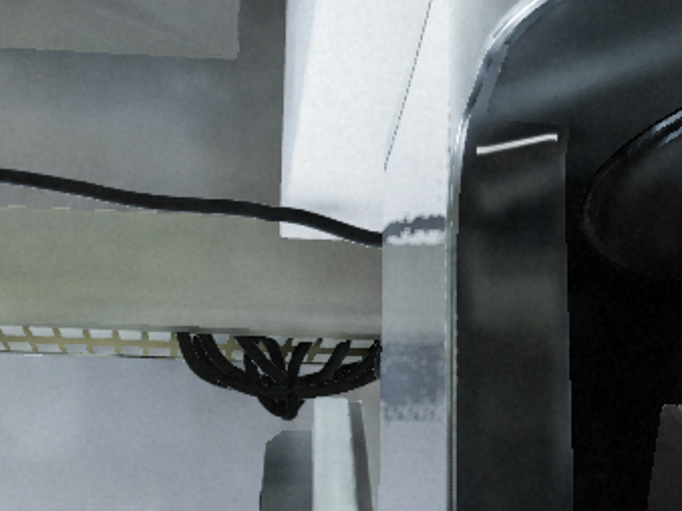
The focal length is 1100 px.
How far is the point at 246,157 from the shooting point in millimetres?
562

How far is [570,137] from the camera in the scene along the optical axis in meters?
0.171

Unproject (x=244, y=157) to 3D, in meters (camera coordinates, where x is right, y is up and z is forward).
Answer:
(-0.049, 0.050, 0.562)

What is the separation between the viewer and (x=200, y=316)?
46.8cm

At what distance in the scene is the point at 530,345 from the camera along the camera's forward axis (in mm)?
161

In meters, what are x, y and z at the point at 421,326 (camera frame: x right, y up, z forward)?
(0.015, -0.013, 0.201)

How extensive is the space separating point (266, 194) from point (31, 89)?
0.435 feet

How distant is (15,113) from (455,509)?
1.491 feet

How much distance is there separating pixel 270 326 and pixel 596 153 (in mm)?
302

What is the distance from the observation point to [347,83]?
0.264 meters

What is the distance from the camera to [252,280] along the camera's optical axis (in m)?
0.475

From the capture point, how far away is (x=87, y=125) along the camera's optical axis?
559 mm

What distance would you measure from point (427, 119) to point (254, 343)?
0.941 feet

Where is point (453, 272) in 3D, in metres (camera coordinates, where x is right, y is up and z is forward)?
(0.017, -0.003, 0.165)

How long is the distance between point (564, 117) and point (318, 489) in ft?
0.219

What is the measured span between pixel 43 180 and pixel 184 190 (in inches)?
7.96

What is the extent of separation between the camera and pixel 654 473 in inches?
6.46

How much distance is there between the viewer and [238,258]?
18.77 inches
